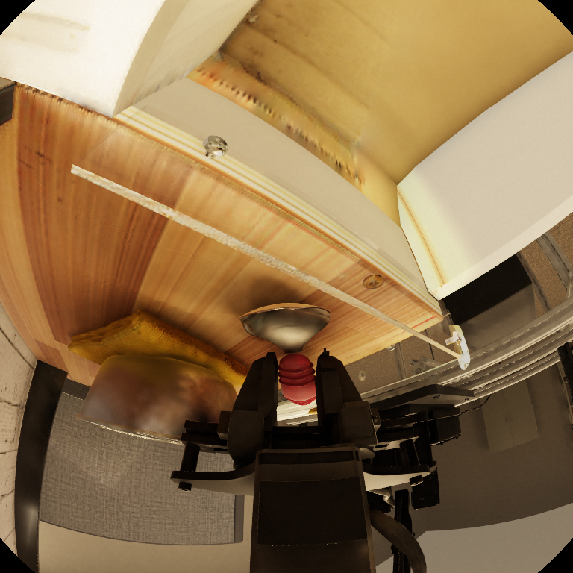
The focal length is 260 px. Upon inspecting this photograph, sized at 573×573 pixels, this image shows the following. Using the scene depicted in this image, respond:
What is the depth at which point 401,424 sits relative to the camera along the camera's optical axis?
0.093 metres

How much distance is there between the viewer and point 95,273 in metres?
0.090

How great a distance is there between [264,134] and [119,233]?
0.066 metres

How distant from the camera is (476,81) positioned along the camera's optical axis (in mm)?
99

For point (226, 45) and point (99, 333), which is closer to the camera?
point (226, 45)

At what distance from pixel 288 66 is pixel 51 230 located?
139 mm

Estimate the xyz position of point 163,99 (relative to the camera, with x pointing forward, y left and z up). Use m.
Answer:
(0.063, 0.039, 0.060)

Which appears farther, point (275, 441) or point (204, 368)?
point (204, 368)

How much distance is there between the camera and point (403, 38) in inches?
3.49

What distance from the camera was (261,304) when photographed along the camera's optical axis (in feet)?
0.355

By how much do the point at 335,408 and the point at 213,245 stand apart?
75mm

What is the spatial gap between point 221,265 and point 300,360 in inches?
2.28

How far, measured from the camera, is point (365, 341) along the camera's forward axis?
0.141 m

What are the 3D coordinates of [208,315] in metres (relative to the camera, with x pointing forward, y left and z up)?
(0.115, 0.035, -0.013)

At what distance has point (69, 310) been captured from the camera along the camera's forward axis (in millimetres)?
115

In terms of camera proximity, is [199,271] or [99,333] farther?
[99,333]

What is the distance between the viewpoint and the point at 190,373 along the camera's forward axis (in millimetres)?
131
